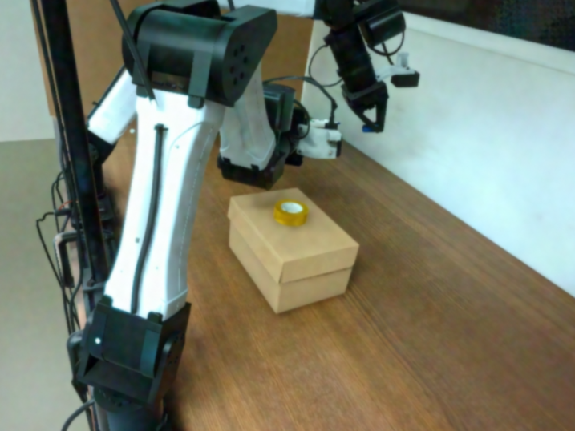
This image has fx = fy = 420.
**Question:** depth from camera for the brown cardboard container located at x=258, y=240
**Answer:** 64.4 centimeters from the camera.

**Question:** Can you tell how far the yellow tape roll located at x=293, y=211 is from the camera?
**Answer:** Looks like 69.8 centimeters.

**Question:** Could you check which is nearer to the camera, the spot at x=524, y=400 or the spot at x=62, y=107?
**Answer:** The spot at x=62, y=107 is closer to the camera.

